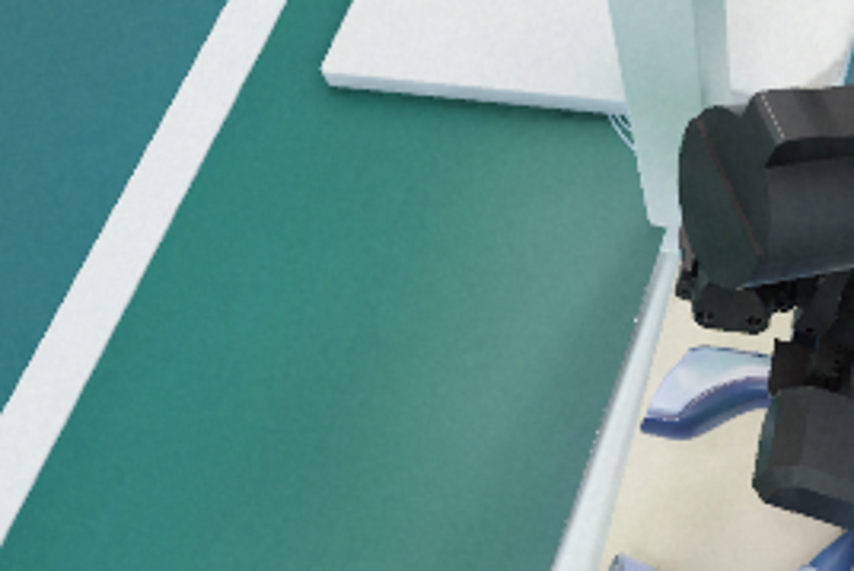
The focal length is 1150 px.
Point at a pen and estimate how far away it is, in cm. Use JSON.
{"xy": [699, 400], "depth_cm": 52.6}
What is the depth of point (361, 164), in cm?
71.8
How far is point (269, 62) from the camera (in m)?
0.765
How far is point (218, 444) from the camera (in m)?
0.651
